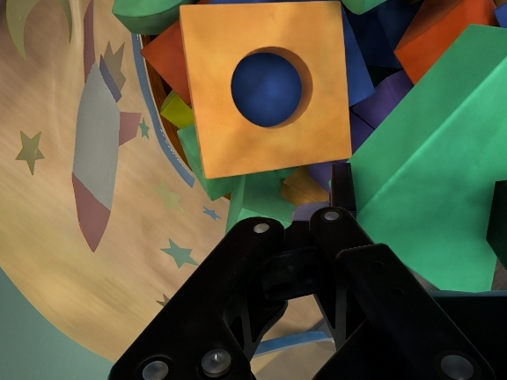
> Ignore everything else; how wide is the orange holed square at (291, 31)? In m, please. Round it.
I'd put it at 0.07 meters.
